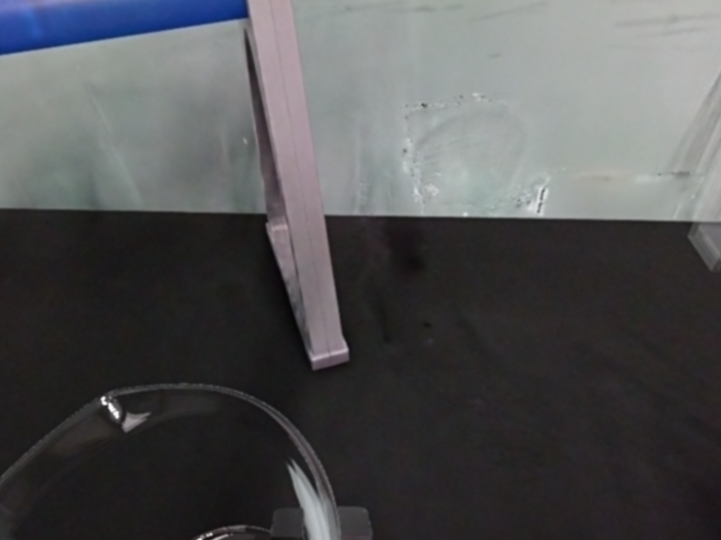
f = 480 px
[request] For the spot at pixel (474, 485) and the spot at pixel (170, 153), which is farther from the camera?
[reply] spot at pixel (170, 153)
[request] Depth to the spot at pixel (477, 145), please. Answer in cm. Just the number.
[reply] 40.6
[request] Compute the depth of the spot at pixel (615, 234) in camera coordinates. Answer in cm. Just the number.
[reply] 41.9
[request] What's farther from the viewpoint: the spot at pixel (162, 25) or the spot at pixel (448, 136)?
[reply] spot at pixel (448, 136)
